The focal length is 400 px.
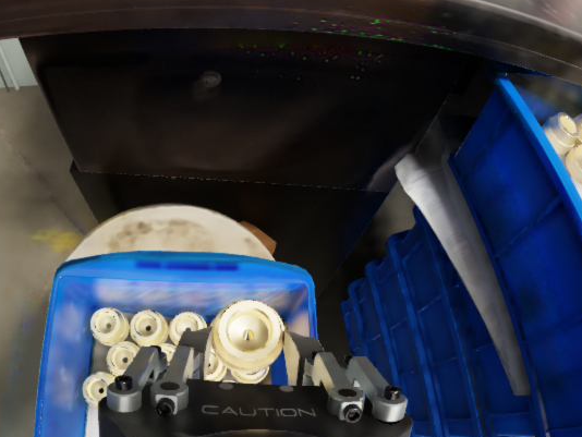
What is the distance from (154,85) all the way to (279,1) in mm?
151

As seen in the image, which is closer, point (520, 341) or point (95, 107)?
point (520, 341)

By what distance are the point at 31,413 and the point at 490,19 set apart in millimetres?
987

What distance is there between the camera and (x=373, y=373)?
12.8 cm

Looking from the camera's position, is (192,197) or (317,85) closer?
(317,85)

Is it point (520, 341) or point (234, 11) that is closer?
point (234, 11)

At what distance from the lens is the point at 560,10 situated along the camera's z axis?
0.876ft

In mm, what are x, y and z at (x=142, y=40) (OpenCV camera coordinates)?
(-117, -143, 285)

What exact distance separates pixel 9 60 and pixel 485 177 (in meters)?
1.304

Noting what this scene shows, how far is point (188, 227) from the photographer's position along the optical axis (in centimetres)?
47.2

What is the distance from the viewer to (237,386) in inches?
4.88

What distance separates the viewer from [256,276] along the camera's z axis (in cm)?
34.2

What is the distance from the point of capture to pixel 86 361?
1.196 ft

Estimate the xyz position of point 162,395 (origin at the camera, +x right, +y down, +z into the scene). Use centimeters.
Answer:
(-3.4, 4.9, 9.9)

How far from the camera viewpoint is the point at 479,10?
243 millimetres

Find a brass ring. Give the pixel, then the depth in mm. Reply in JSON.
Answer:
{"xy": [243, 354], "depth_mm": 193}

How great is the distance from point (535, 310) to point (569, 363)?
58 mm

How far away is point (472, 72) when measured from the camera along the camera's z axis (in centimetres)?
101.6
